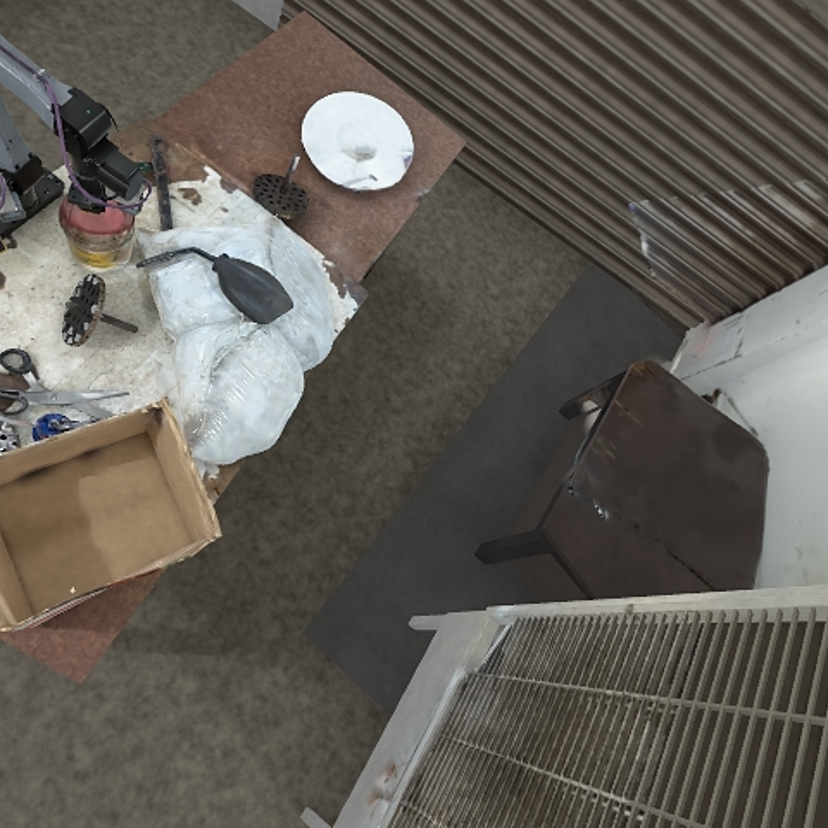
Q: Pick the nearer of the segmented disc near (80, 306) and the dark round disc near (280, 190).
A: The segmented disc.
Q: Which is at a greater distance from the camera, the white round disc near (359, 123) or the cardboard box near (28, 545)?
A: The white round disc.
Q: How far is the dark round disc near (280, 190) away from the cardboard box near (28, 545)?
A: 104 cm.
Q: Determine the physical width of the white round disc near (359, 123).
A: 33 cm.
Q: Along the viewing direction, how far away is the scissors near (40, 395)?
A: 126 cm.
